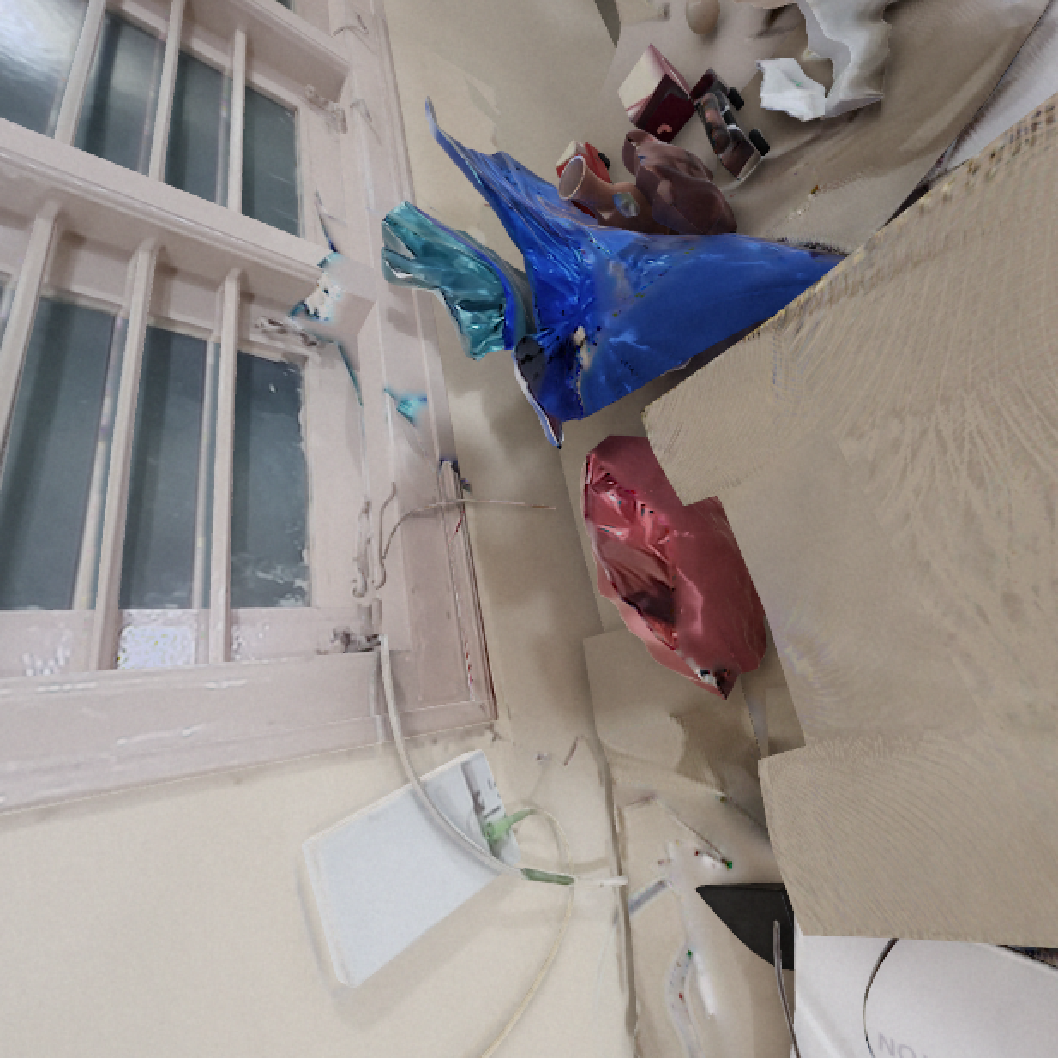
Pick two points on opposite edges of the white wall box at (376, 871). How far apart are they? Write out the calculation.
True span: about 8.2 cm
Edges: (337, 821), (424, 932)
Span in pixels = sqrt((424 - 337)^2 + (932 - 821)^2) = 141 px
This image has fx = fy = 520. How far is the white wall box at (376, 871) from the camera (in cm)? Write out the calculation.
Distance = focal length * true span / span in pixels = 520 * 8.2 / 141 = 30.2 cm
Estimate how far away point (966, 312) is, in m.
0.197
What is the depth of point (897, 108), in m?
0.337
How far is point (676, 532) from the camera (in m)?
0.349
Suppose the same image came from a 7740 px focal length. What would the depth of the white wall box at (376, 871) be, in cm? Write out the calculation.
Distance = focal length * true span / span in pixels = 7740 * 8.2 / 141 = 450.1 cm
